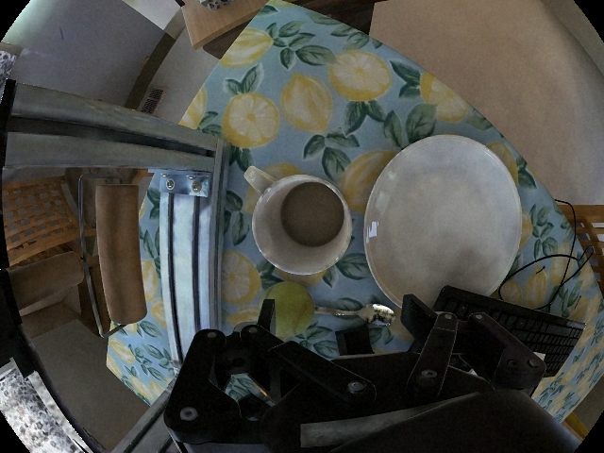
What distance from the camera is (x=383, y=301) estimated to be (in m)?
0.30

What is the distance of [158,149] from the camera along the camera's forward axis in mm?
162

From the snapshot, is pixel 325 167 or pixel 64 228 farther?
pixel 64 228

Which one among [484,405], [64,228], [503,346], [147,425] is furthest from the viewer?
[64,228]

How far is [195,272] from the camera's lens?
11.66 inches

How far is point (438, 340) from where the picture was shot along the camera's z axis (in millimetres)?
81

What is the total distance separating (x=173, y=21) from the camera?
87.7cm

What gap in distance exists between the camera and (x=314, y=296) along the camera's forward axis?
31.0cm

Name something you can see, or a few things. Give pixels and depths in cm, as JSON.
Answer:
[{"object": "white plate", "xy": [470, 217], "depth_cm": 25.5}, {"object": "metal spoon", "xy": [388, 317], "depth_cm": 28.5}, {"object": "wooden cylinder", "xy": [121, 285], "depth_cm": 15.5}]

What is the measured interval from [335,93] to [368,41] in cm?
9.4

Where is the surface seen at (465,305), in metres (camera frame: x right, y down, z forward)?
(0.197, 0.095, 0.236)

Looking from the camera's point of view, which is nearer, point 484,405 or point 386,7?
point 484,405

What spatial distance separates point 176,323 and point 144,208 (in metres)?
0.19

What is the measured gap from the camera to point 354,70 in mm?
255

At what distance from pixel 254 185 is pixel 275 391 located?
16.5 centimetres

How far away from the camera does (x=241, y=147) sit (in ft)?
0.96

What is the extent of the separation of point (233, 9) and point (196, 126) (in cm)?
22.0

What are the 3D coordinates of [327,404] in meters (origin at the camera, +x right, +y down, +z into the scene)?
(0.008, 0.054, 0.060)
